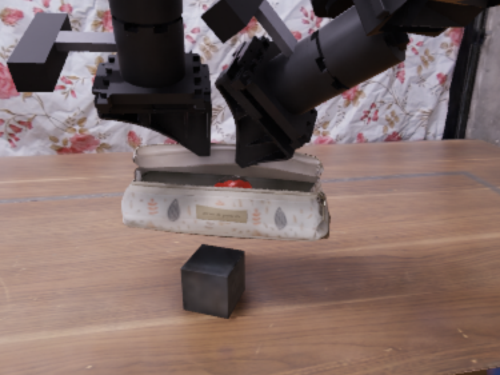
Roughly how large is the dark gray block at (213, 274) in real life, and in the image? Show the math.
Physical size: about 7.1 cm
Opposite edges: (206, 314), (218, 247)
Size in the image = sqrt((218 - 206)^2 + (314 - 247)^2) = 68 px
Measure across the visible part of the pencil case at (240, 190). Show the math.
Physical size: about 20.0 cm
Opposite edges: (130, 183), (326, 197)
Size in the image = sqrt((326 - 130)^2 + (197 - 183)^2) = 196 px
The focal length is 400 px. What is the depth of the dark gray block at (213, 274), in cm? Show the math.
Depth = focal length * physical size / size in the image = 400 * 7.1 / 68 = 41.8 cm
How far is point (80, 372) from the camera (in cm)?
35.0
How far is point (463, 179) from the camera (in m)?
0.83
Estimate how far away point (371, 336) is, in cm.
39.9
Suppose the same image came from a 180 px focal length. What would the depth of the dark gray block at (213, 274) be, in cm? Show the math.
Depth = focal length * physical size / size in the image = 180 * 7.1 / 68 = 18.8 cm
